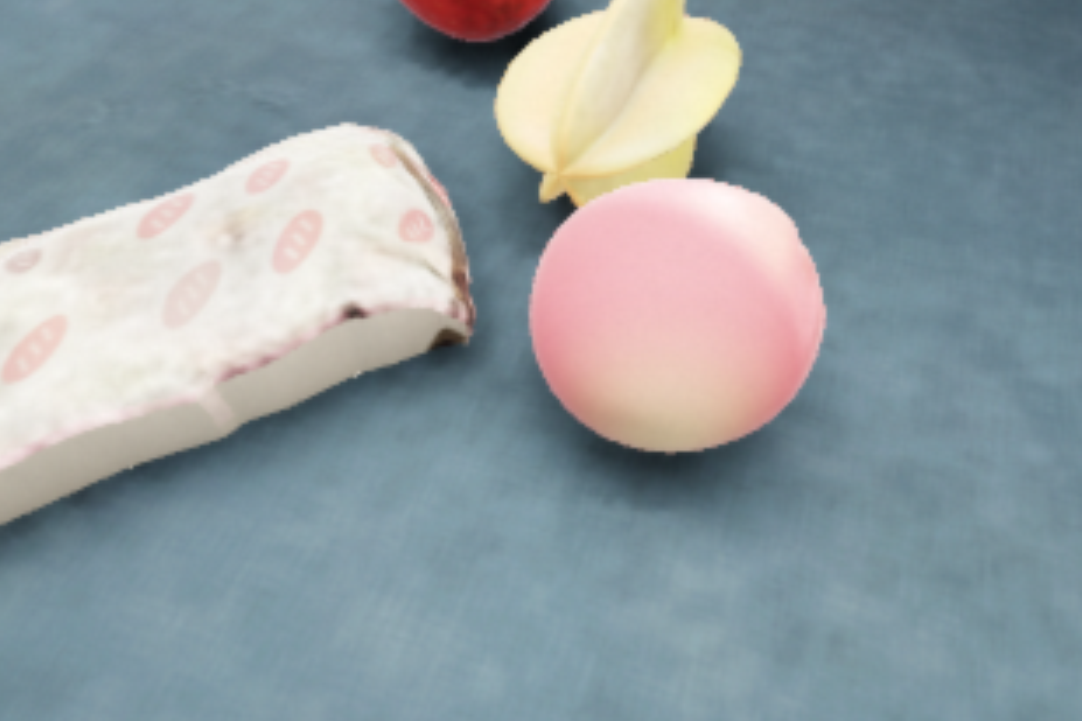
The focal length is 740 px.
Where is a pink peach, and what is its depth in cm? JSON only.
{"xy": [646, 365], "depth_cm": 15.9}
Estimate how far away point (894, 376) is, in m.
0.22
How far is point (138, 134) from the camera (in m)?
0.26
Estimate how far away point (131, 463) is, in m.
0.20
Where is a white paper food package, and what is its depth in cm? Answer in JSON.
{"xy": [281, 295], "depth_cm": 18.9}
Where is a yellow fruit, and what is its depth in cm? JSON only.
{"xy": [600, 89], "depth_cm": 19.9}
